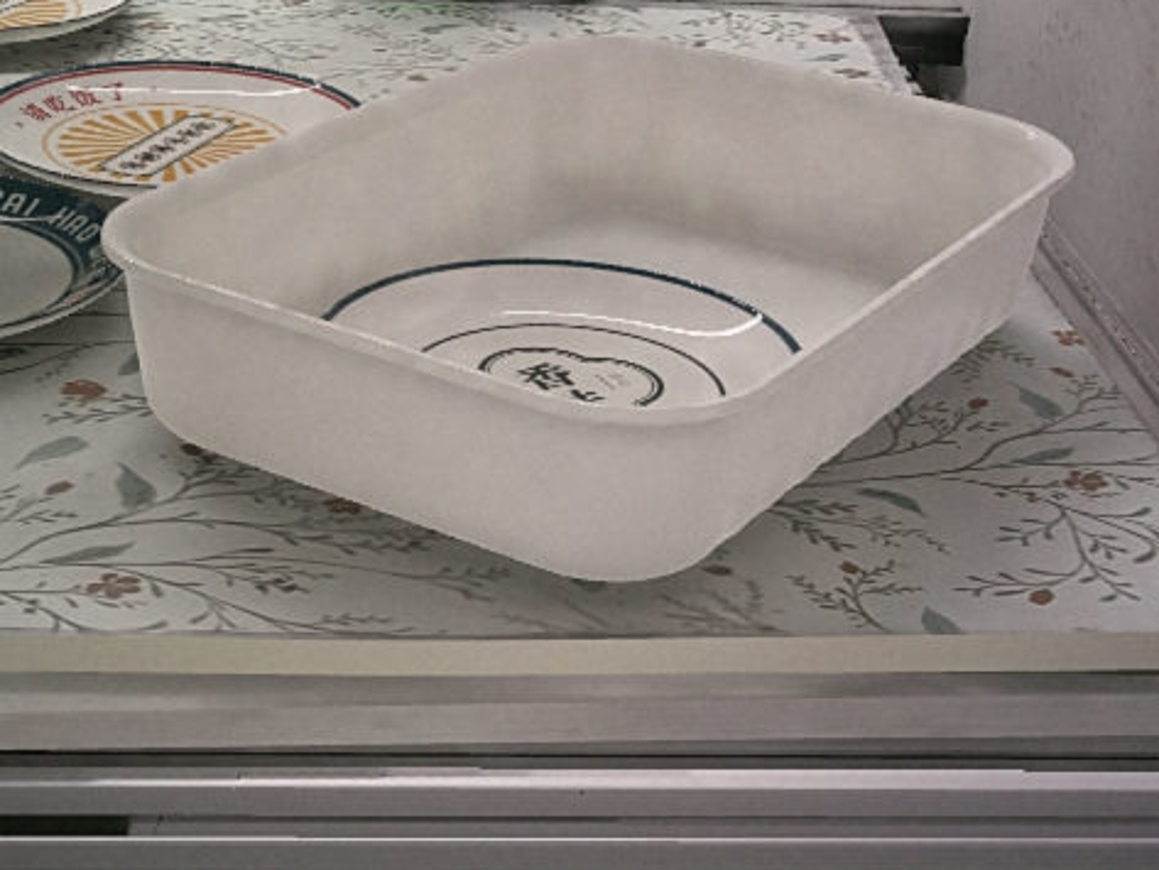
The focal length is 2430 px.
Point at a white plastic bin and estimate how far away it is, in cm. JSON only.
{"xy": [356, 202], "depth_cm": 94.9}
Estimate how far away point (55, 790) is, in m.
0.686
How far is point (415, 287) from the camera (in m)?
0.930
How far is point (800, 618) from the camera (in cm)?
75.5
